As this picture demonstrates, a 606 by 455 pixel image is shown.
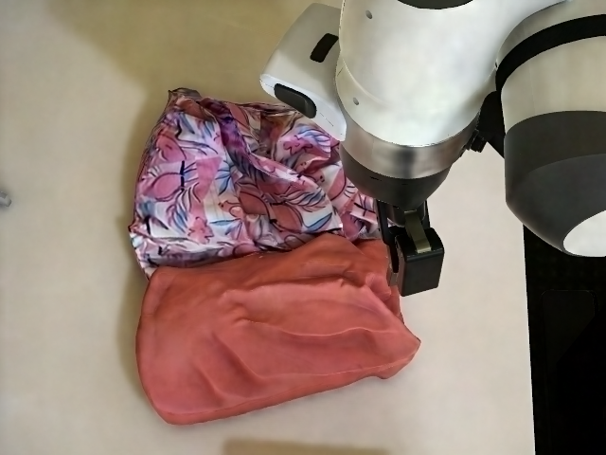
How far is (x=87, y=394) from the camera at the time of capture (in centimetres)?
106.4

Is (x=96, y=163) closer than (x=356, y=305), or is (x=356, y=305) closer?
(x=356, y=305)

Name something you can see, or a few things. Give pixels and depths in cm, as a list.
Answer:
- plain coral red cloth (345, 321): 101.1 cm

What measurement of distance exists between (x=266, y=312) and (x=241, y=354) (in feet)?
0.145

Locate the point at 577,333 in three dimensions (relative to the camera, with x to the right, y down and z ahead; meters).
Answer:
(0.467, 0.180, 1.964)

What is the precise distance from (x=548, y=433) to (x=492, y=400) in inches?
35.25

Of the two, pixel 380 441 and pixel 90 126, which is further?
pixel 90 126

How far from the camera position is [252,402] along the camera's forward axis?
102.2cm

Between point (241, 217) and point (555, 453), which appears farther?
point (555, 453)

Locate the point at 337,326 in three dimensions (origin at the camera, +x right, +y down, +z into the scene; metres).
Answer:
(0.030, 0.087, 1.011)

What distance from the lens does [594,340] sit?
1712mm

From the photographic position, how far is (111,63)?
1201mm

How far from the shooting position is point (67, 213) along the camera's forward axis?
44.64 inches

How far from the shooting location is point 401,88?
59.7 centimetres

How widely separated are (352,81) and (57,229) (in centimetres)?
56.4

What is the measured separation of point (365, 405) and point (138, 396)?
21.0cm

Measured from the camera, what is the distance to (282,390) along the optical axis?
102.0cm

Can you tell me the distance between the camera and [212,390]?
1013 mm
